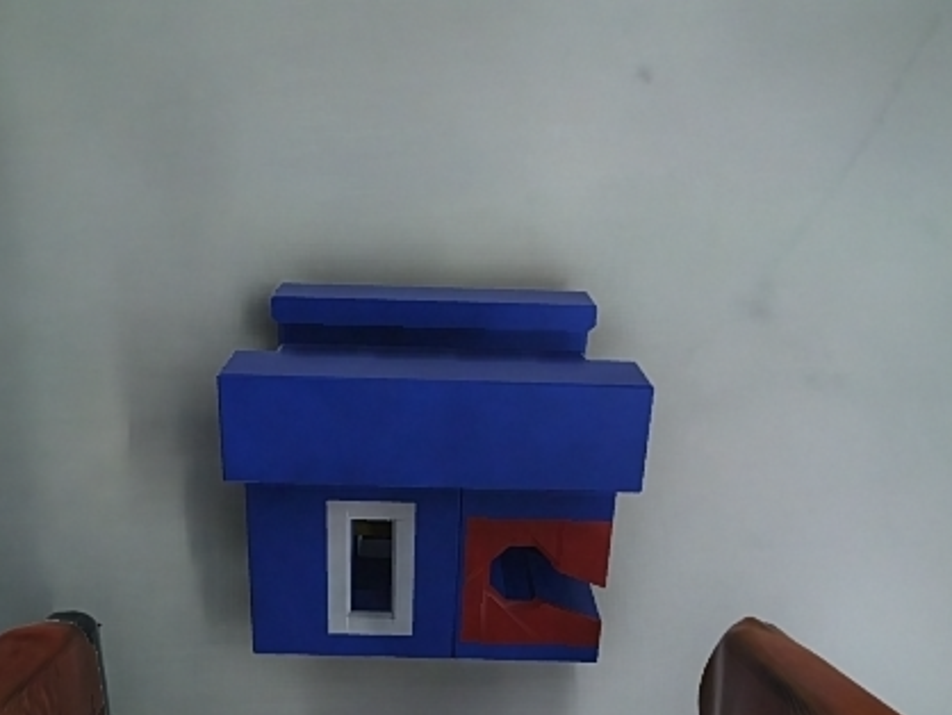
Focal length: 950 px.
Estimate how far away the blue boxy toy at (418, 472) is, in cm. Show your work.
Actual span ≈ 5.0 cm
Opposite edges: (223, 467), (642, 478)
Span in the image = sqrt((642 - 223)^2 + (478 - 467)^2) = 419 px
Depth = focal length * actual span / span in the image = 950 * 5.0 / 419 = 11.3 cm
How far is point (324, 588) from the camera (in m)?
0.13
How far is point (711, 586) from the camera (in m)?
0.16
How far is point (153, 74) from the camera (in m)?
0.16
